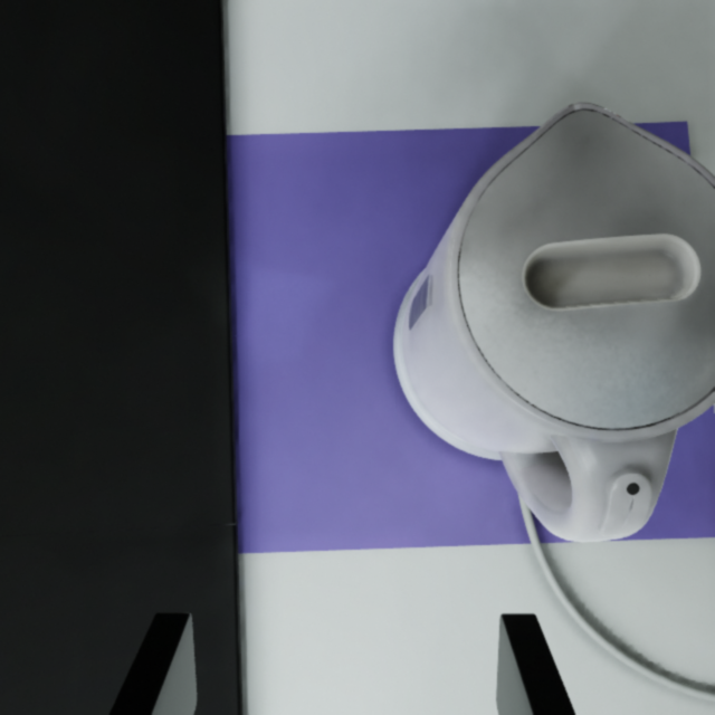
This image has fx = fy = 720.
**Question:** Looking at this photo, would you say the white electric kettle at (542, 277) is nearer to the camera than the point at (441, 485)?
**Answer:** yes

**Question:** Which lies at a shorter distance from the camera: the white power cord at (545, 569) or the point at (696, 169)?
**Answer:** the point at (696, 169)

**Question:** Need depth of the point at (36, 11) from the camera.
**Answer:** 18.2 inches

**Question:** How far into the scene is the point at (244, 239), counting from the camera?
**Answer:** 17.9 inches

**Question:** Length of the straight line joining the white power cord at (545, 569) and the point at (603, 94)?
**Answer:** 12.0 inches

**Question:** Depth to the point at (603, 94), please.
**Answer:** 18.5 inches

